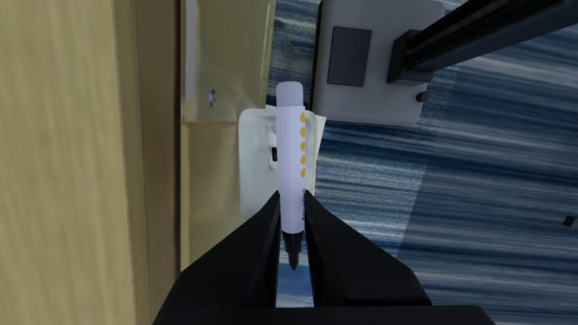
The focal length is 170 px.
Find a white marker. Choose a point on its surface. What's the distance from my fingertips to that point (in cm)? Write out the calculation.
Where the fingertips would meet: pixel (292, 197), depth: about 11.7 cm
White marker: pixel (285, 138), depth: about 9.2 cm
Ahead = object depth - fingertip depth = 9.2 - 11.7 = -2.5 cm
Right of the fingertips: about -0.4 cm
Down from the fingertips: about -3.6 cm
Total distance = sqrt(ahead^2 + right^2 + down^2) = sqrt((-2.5)^2 + (-0.4)^2 + (-3.6)^2) = 4.4 cm
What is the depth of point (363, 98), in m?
0.704
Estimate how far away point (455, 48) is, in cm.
43.4
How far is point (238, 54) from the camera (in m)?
0.283
